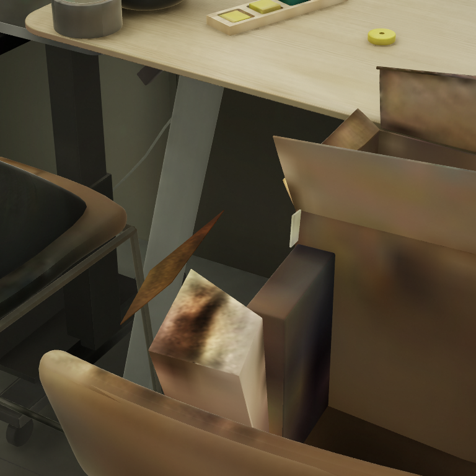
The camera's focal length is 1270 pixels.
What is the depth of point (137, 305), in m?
1.211
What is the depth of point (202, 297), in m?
1.215
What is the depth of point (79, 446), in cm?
121.0
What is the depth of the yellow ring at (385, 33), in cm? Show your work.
Actual span ≈ 3.8 cm
Edges: (367, 36), (396, 36)
Apparent span = 396 − 367 = 29 px
Distance = focal length × actual span ÷ apparent span = 1270 × 3.8 ÷ 29 = 166.4 cm
